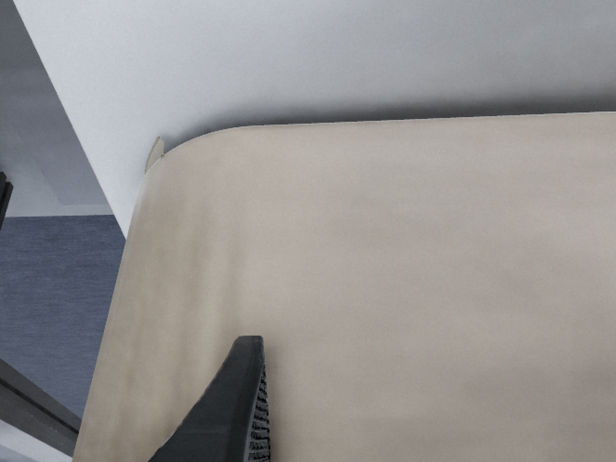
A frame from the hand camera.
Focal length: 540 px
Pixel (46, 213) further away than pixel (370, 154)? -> yes
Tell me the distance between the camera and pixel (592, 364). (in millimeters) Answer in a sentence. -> Its depth is about 133 mm.
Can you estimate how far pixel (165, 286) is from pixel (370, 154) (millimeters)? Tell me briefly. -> ~76 mm
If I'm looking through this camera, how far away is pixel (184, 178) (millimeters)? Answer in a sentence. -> It's about 176 mm away.
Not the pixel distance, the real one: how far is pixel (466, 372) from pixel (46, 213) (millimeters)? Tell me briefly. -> approx 681 mm
